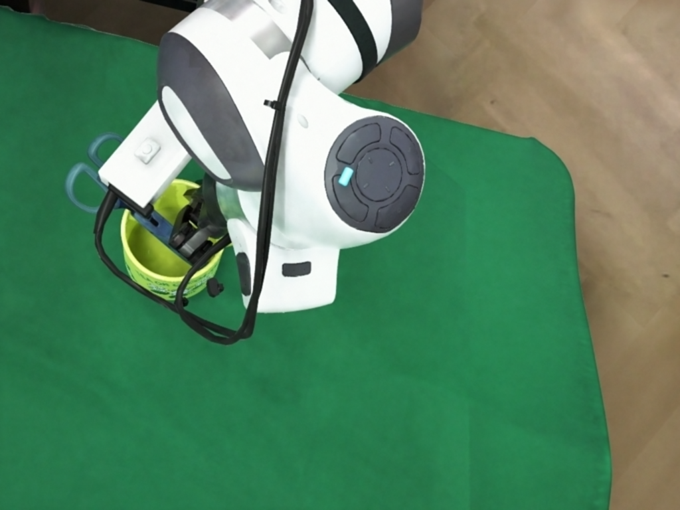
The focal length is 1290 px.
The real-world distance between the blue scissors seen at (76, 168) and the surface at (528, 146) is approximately 0.47 metres.
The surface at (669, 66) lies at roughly 2.15 metres from the camera.
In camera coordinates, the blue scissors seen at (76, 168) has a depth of 0.99 metres.
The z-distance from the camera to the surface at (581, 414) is 1.20 metres.
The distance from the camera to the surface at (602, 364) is 2.02 metres.
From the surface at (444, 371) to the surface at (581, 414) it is 0.14 metres.
